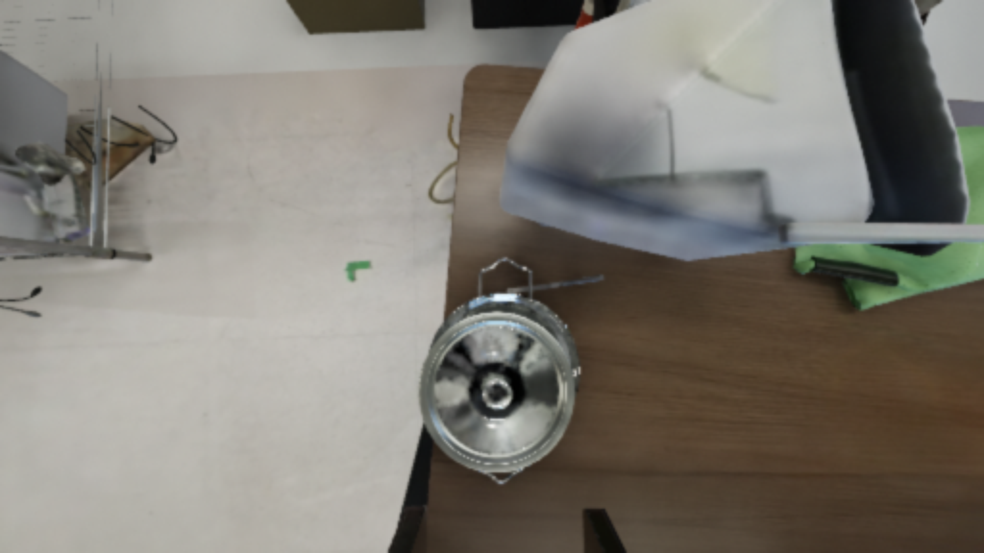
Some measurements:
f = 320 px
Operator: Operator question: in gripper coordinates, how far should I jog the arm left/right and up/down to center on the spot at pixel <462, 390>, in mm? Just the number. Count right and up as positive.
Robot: (-23, 24)
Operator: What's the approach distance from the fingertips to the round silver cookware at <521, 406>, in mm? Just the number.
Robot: 80
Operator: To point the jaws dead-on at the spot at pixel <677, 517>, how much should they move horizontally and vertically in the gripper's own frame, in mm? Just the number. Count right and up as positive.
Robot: (130, -77)
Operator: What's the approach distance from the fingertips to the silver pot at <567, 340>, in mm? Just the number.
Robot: 87
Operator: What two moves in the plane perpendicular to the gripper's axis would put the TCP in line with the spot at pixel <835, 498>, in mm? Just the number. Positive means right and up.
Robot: (245, -64)
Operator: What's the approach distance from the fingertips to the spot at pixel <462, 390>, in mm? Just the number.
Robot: 80
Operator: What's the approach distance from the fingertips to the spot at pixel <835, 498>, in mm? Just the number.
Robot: 116
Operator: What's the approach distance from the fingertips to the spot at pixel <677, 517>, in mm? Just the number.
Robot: 115
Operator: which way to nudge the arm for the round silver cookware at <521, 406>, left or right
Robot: right
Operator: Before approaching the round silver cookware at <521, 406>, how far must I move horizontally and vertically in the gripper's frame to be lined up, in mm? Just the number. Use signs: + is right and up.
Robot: (14, 15)
